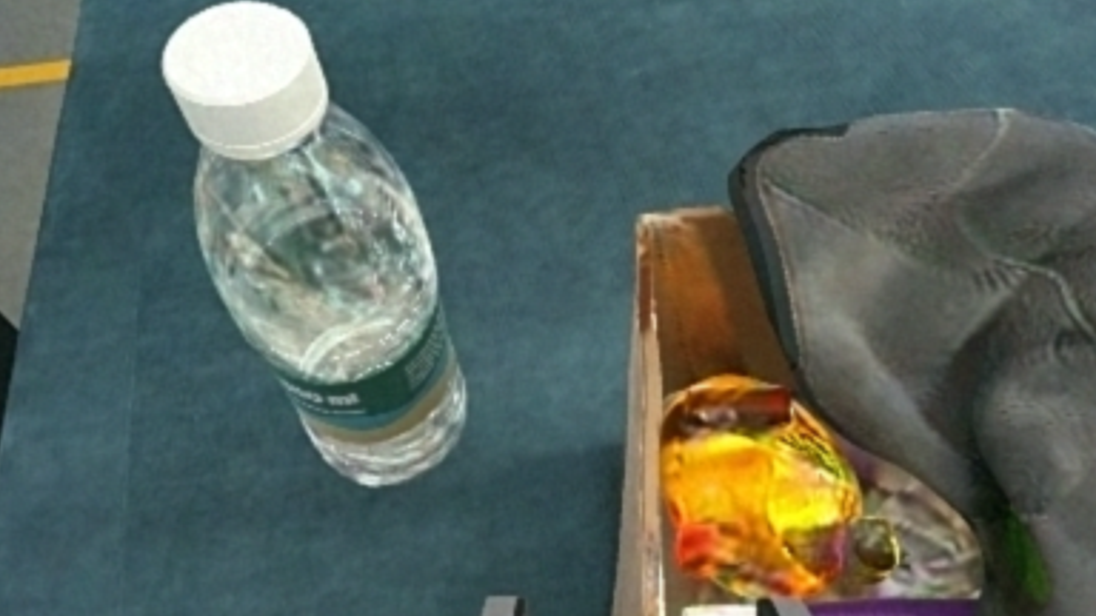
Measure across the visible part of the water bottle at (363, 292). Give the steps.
Actual size ≈ 6.0 cm
Opposite edges: (242, 334), (436, 268)
Size in pixels = √((436 - 242)² + (334 - 268)²) = 205 px
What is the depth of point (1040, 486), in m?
0.21
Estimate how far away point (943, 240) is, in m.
0.23
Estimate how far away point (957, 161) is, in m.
0.25
